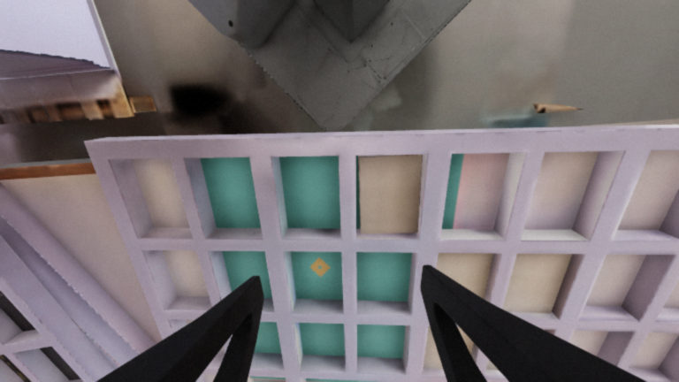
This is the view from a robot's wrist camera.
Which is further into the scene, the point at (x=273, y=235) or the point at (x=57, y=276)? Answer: the point at (x=57, y=276)
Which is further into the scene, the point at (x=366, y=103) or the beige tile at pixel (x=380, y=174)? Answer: the point at (x=366, y=103)
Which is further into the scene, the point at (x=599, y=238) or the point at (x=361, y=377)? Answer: the point at (x=361, y=377)
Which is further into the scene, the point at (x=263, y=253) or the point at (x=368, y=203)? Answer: the point at (x=263, y=253)
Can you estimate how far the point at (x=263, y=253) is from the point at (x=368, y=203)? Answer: 92 mm
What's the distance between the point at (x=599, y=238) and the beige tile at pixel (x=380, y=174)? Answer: 141 mm
